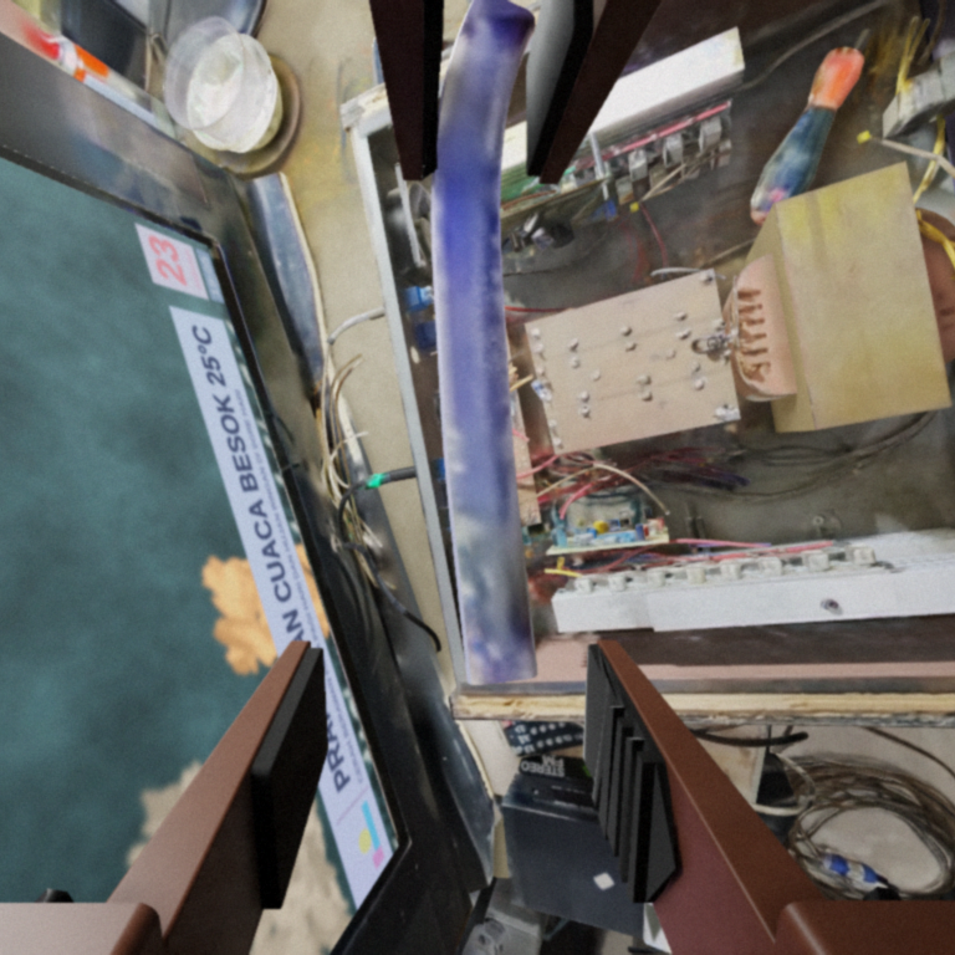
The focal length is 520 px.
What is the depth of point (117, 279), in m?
0.357
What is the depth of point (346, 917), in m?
0.352
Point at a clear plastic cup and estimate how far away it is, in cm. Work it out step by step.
Location: (209, 40)
Edge pixels: (169, 111), (251, 55)
Apparent size = √((251 - 169)² + (111 - 55)²) = 99 px
Real size ≈ 10.3 cm
Depth = focal length · real size / apparent size = 520 · 10.3 / 99 = 54.1 cm
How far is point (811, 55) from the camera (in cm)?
37.0
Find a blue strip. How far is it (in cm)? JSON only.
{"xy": [461, 290], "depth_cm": 10.9}
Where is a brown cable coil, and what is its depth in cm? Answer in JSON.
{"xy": [833, 769], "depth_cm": 95.3}
